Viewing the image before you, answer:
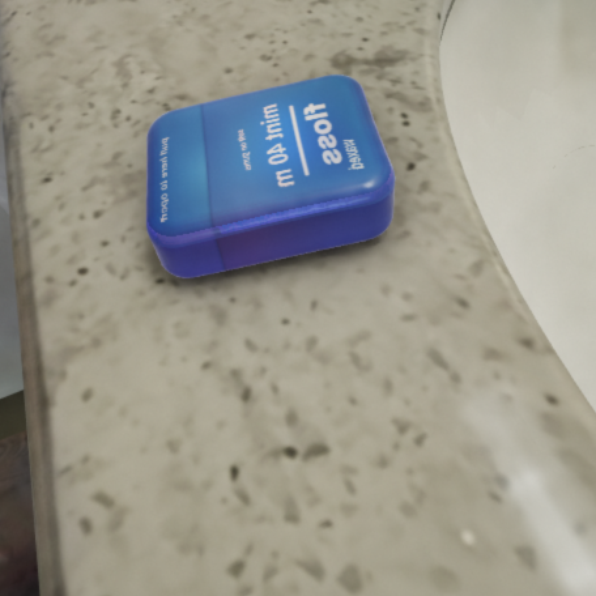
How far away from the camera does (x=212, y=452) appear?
9.4 centimetres

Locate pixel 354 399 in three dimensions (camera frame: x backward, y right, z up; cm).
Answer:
(-9.6, 1.0, -1.8)

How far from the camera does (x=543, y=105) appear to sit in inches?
10.06

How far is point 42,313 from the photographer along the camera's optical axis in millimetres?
115

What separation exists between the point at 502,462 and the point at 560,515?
0.035ft

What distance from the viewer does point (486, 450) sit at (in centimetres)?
8.9

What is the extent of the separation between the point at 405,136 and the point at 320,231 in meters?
0.042

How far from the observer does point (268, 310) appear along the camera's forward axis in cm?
10.8

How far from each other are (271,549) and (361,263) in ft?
0.188

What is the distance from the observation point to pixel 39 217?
0.130 meters

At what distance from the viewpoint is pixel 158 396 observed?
10.1 centimetres

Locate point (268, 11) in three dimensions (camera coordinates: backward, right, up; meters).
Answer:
(-0.167, -0.010, 0.095)

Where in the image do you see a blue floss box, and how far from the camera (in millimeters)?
[208, 170], 107 millimeters

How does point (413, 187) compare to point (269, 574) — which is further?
point (413, 187)

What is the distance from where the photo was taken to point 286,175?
0.103 metres

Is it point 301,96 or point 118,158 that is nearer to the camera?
point 301,96

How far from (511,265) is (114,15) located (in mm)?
182

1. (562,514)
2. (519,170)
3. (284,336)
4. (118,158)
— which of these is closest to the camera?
(562,514)
